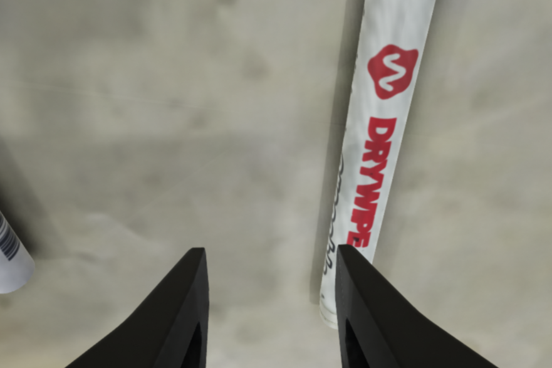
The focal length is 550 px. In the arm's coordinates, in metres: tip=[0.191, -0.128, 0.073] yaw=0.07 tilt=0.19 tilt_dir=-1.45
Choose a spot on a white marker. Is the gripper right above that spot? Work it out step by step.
White marker: at (368, 172)
Going straight down, the gripper lands at: (266, 137)
Gap right in the picture ≈ 0.025 m
Gap up in the picture ≈ 0.000 m
Picture right, in the arm's axes = (cos(yaw), sin(yaw)) = (cos(0.07), sin(0.07)) = (0.998, 0.070)
Picture up, in the arm's axes = (-sin(yaw), cos(yaw)) = (-0.070, 0.998)
Move = gap right * picture right + gap up * picture up = 0.025 * (0.998, 0.070) + 0.000 * (-0.070, 0.998) = (0.025, 0.002) m
Target = tip + move = (0.191, -0.128) + (0.025, 0.002) = (0.216, -0.126) m
Distance to move = sqrt(0.025^2 + 0.002^2) = 0.025 m
Lined up (within 0.02 m)? 0.025 >= 0.02, so no
